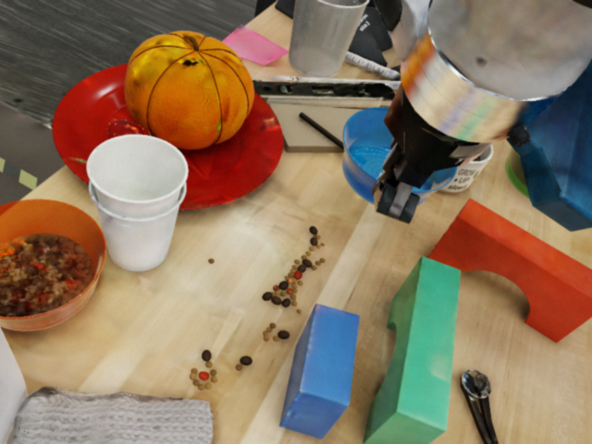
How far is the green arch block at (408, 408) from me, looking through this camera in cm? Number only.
36.2
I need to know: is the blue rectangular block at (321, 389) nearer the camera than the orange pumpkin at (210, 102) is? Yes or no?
yes
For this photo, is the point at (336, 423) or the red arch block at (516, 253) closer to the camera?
point at (336, 423)
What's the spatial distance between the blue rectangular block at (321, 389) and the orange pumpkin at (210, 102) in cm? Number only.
29.9
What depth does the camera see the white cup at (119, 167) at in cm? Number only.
43.9
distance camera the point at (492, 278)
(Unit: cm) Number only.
56.5
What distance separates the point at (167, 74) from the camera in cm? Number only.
50.0
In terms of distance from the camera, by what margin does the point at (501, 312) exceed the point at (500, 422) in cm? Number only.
8.1
